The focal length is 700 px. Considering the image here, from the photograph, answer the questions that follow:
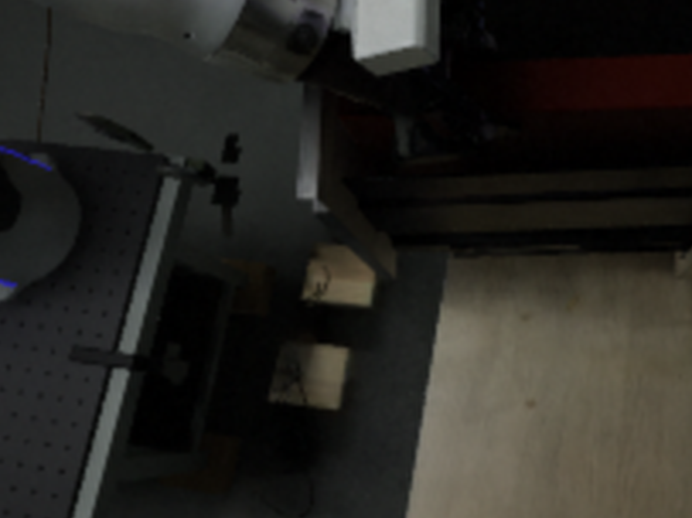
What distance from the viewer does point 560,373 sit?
2.455 feet

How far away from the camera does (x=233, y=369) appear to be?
179.4 cm

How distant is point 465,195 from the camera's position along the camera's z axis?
1.908 feet

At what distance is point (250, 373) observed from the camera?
70.12 inches

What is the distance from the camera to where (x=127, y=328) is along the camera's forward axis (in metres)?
0.890

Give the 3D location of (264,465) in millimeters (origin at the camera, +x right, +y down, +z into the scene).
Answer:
(-175, 477, 1720)

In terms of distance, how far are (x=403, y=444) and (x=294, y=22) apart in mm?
1409

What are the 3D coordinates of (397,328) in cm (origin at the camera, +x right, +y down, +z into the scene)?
(13.6, 16.6, 170.9)

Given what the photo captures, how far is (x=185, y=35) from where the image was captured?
36.0 centimetres

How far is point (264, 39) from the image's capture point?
1.175 ft

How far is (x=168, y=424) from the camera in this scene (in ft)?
5.011

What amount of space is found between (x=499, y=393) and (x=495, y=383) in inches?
0.45

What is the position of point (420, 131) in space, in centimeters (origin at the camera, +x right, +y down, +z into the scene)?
(4.8, -8.0, 42.3)

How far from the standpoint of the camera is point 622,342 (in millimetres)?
738
